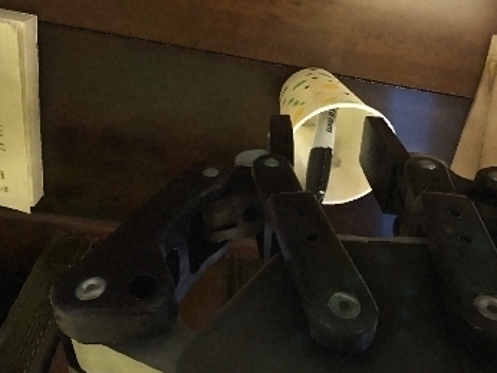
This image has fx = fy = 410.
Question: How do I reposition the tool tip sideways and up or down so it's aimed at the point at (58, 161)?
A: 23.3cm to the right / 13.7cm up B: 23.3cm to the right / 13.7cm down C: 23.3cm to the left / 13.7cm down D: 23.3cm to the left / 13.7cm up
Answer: C

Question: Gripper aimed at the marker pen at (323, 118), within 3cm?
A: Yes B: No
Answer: B

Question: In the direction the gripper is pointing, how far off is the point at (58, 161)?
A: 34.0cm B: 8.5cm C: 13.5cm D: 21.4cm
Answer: D

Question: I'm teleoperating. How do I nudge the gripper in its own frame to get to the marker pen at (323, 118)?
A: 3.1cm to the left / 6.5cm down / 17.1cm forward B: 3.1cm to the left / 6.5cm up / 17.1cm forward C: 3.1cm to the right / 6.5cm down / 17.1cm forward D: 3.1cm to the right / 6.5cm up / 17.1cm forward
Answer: C

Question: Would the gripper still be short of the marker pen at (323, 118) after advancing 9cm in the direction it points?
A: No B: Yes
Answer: B

